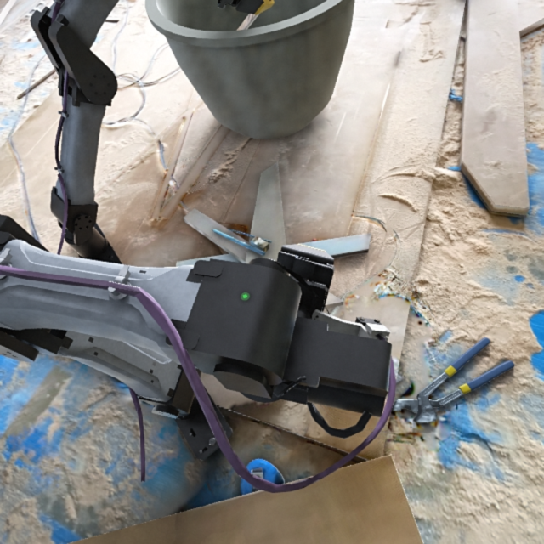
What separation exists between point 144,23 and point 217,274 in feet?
5.183

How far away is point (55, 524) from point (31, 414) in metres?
0.203

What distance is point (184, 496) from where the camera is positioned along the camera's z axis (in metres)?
0.612

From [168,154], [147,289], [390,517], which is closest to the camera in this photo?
[147,289]

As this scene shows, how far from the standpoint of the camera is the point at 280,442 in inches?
24.77

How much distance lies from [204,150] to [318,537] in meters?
0.882

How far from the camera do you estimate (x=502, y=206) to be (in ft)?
2.551

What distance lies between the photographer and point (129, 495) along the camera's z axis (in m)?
0.625

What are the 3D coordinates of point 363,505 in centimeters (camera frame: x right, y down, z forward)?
(12.7, 32.4, 52.3)

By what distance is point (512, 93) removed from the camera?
938 mm

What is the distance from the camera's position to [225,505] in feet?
1.796

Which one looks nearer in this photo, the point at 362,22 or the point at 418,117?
the point at 418,117

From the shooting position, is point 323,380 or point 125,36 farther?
point 125,36

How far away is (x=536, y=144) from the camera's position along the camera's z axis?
2.890ft

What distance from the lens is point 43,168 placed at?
1.071 metres

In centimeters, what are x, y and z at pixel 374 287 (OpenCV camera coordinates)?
(20.0, 3.1, 73.5)

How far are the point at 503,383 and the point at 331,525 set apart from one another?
36.4cm
